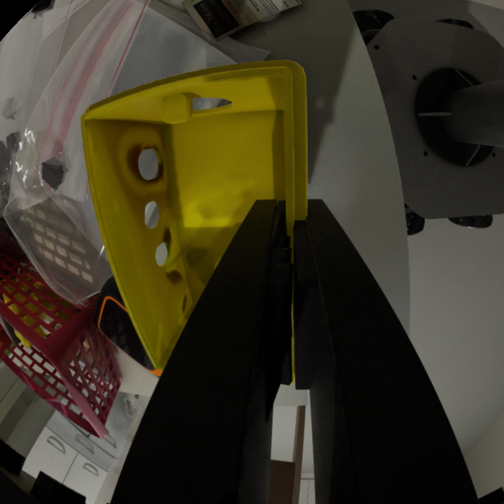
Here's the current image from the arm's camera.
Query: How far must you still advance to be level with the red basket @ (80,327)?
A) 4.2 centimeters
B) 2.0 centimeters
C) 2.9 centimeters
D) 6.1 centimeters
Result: A) 4.2 centimeters
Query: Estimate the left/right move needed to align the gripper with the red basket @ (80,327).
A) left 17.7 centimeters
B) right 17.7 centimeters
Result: A) left 17.7 centimeters
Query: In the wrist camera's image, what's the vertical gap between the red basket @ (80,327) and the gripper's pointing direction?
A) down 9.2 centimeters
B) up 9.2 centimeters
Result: A) down 9.2 centimeters
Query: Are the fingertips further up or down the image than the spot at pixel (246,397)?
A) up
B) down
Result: A) up
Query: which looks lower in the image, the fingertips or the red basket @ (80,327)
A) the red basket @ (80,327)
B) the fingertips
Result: A) the red basket @ (80,327)
